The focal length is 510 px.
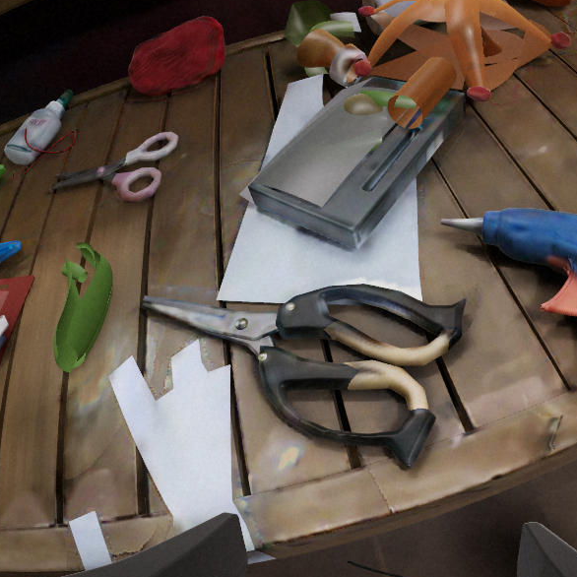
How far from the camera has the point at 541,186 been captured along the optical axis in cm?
28.7

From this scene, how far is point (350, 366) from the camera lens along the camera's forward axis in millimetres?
240

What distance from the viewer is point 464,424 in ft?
0.76

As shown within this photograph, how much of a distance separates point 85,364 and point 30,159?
10.41 inches

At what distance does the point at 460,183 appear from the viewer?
0.31m

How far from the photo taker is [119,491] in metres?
0.24

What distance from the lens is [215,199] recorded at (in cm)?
36.1

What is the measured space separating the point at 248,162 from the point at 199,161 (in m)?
0.04

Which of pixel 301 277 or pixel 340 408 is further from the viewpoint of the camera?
pixel 340 408

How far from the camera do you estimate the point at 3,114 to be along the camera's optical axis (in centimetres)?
55.3

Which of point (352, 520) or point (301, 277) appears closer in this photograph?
point (352, 520)

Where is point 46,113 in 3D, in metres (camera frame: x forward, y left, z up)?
(0.474, 0.258, 0.162)

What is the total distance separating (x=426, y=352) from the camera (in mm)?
232

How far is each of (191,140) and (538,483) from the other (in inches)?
19.31

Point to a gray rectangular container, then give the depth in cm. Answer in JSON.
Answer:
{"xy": [327, 177], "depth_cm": 30.4}

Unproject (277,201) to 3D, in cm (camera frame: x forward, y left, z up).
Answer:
(31.1, 0.7, 5.2)

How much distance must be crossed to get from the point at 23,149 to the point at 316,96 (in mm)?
293

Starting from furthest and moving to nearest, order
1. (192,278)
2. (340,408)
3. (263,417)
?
(340,408), (192,278), (263,417)

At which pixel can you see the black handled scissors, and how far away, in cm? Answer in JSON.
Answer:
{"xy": [305, 373], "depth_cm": 24.5}
